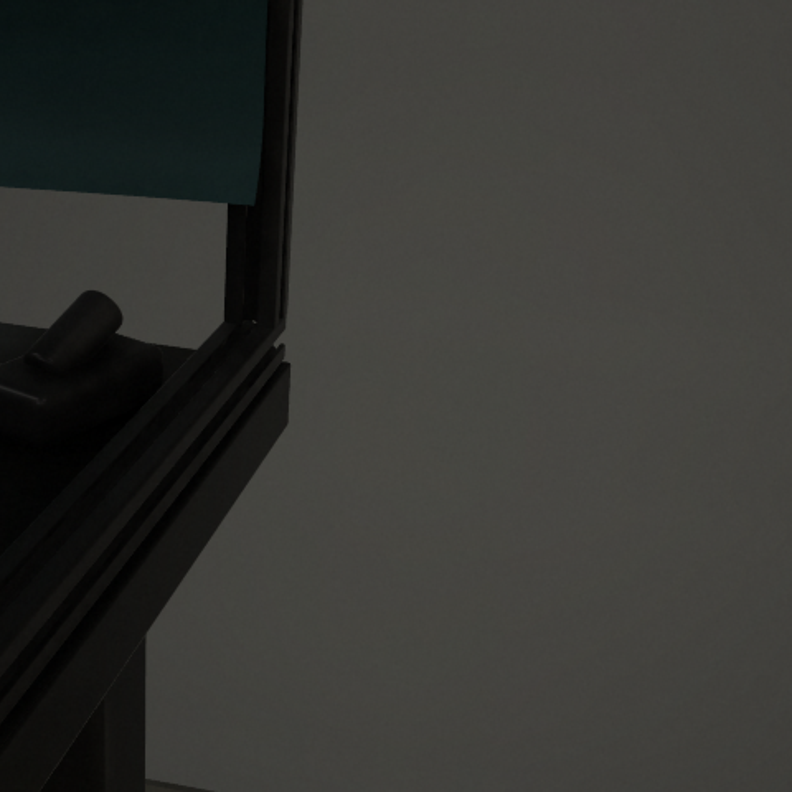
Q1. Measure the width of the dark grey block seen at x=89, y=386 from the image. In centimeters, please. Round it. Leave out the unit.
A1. 3

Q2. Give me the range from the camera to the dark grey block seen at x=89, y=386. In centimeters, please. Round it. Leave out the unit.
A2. 49

